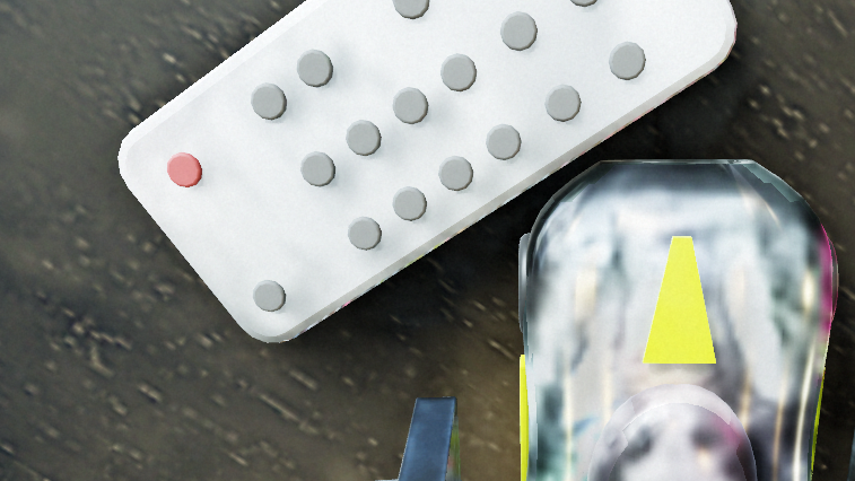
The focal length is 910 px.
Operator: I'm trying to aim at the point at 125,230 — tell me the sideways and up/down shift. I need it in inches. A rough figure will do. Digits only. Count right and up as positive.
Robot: (-4, 1)
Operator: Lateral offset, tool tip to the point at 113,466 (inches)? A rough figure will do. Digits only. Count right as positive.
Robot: -4
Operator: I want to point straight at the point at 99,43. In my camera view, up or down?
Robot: up
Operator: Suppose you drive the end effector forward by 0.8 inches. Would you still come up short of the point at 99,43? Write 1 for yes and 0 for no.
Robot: 0
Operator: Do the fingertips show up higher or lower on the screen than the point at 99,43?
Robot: lower
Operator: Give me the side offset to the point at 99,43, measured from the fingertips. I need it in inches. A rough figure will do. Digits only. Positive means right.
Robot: -4
